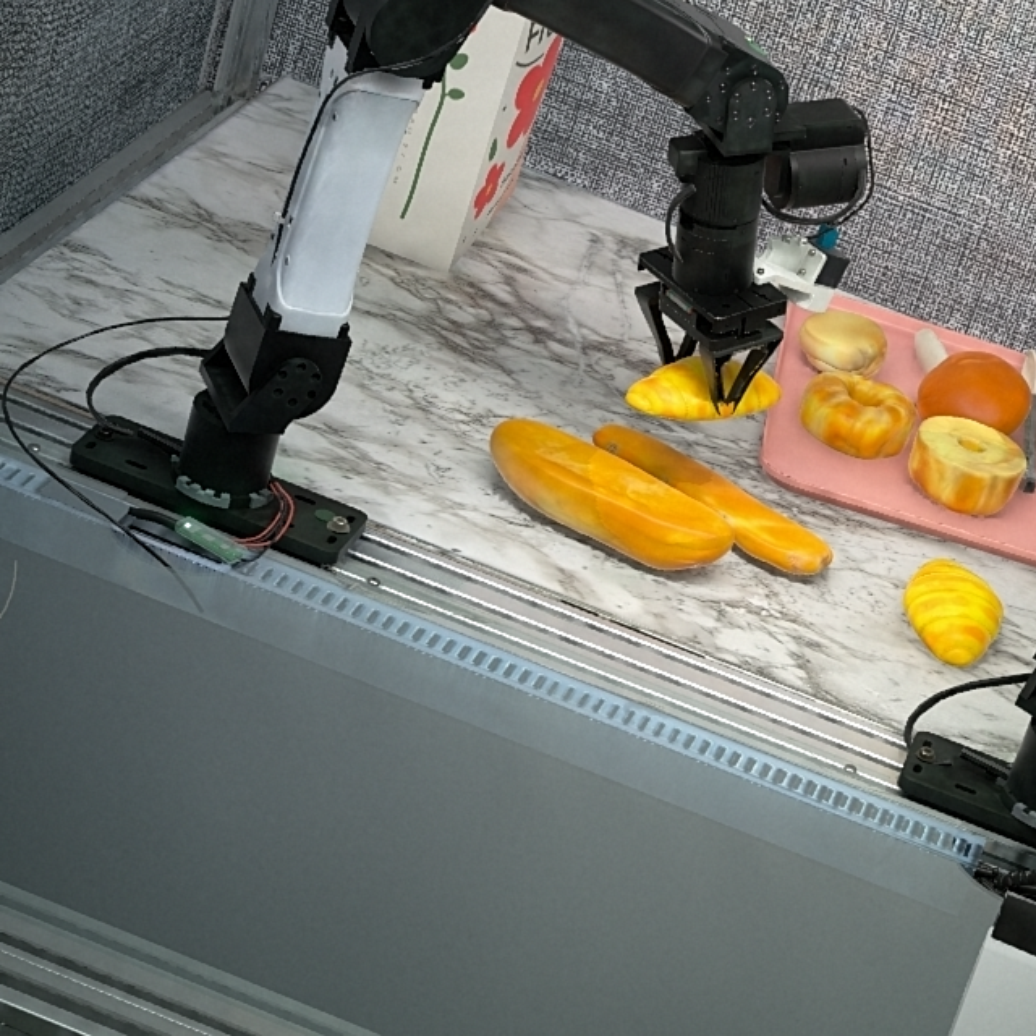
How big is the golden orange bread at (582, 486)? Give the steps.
Physical size ≈ 19.2 cm
Endpoints: (489, 440), (722, 556)
Size in pixels = √((722 - 489)² + (556 - 440)²) = 260 px
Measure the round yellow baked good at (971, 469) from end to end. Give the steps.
Physical size ≈ 8.9 cm
Endpoints: (914, 441), (1014, 491)
Size in pixels = √((1014 - 914)² + (491 - 441)²) = 112 px
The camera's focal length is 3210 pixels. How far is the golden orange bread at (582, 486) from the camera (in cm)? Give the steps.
Depth = focal length · physical size / size in pixels = 3210 · 19.2 / 260 = 237.0 cm
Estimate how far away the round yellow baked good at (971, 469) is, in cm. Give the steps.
Depth = focal length · physical size / size in pixels = 3210 · 8.9 / 112 = 255.1 cm
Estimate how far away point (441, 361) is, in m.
2.508
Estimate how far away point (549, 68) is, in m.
2.658
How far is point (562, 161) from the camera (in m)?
2.930
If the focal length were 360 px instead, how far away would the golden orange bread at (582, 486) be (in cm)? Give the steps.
Depth = focal length · physical size / size in pixels = 360 · 19.2 / 260 = 26.6 cm
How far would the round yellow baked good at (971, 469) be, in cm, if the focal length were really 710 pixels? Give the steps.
Depth = focal length · physical size / size in pixels = 710 · 8.9 / 112 = 56.4 cm
